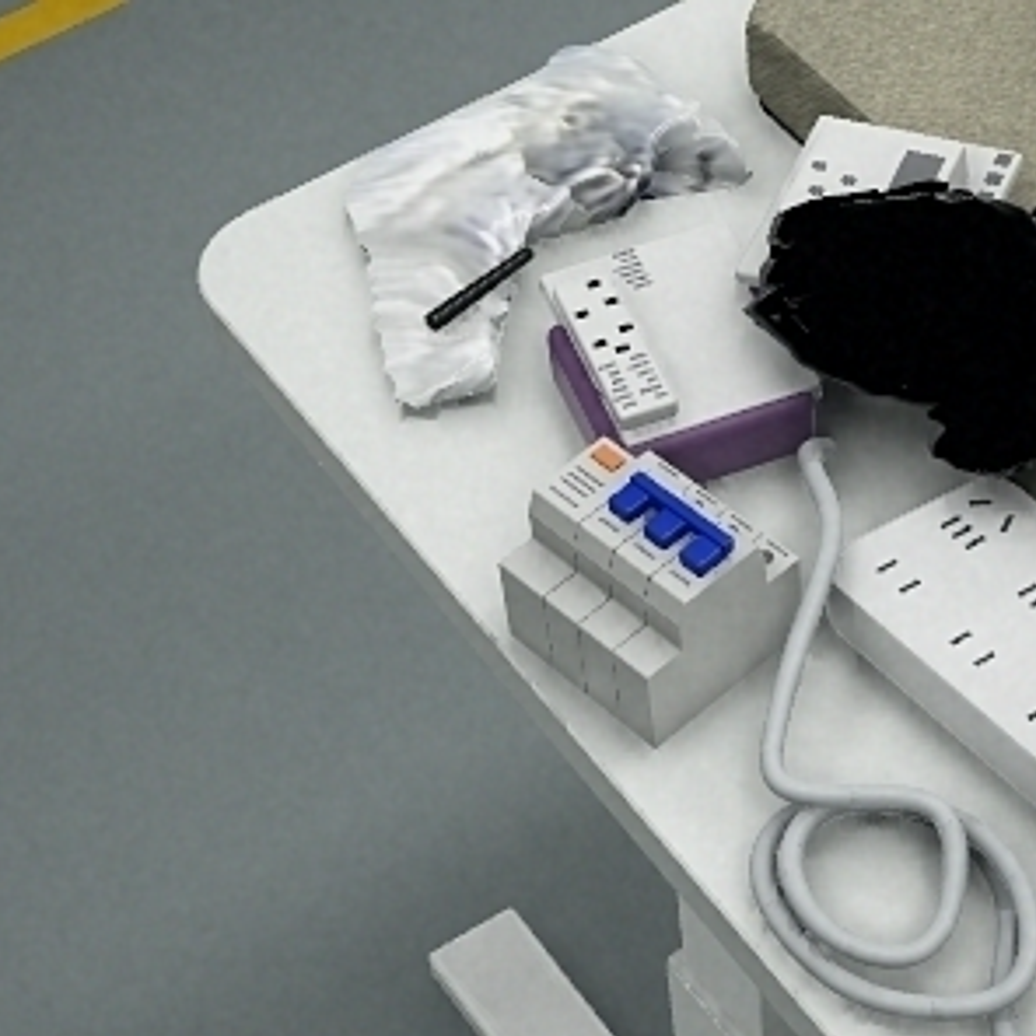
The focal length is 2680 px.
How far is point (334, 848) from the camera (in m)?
1.838
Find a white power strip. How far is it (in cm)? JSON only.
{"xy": [971, 642], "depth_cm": 93.7}
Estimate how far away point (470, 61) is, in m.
2.315
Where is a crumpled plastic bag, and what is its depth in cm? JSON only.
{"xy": [617, 127], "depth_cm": 112.6}
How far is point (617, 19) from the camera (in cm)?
233.3
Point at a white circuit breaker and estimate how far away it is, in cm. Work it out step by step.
Pixel: (603, 551)
Edge pixels: (532, 500), (749, 671)
Size in pixels = √((749 - 532)² + (671 - 500)²) = 276 px
Physical size ≈ 10.0 cm
Depth = focal length · physical size / size in pixels = 2680 · 10.0 / 276 = 97.1 cm
